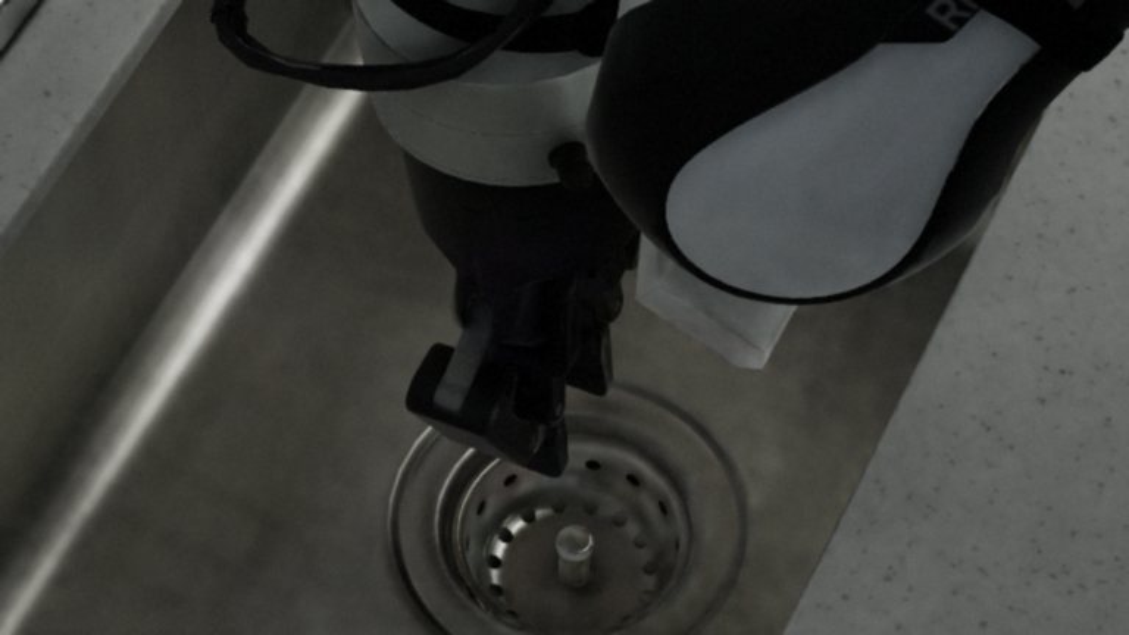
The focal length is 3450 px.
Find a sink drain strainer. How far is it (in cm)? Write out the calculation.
Location: (549, 557)
Opposite edges: (452, 532), (692, 532)
Apparent size = 692 - 452 = 240 px
True size ≈ 8.1 cm
Distance = focal length · true size / apparent size = 3450 · 8.1 / 240 = 116.4 cm
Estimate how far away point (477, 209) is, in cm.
98.5
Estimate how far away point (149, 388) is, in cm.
118.0
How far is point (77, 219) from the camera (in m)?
1.12
